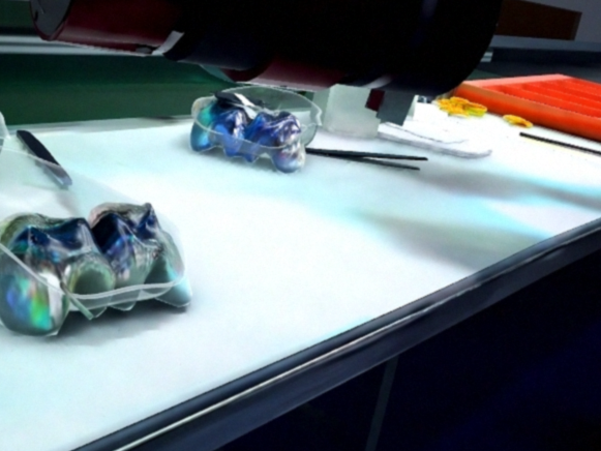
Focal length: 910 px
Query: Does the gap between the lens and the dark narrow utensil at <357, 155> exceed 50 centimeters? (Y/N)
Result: Y
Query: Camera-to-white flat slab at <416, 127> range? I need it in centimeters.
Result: 98.0
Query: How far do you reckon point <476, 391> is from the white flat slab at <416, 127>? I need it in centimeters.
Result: 130.9
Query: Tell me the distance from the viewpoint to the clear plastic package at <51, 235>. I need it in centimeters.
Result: 39.6
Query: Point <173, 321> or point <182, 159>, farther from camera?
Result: point <182, 159>
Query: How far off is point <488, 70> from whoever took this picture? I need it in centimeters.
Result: 187.7
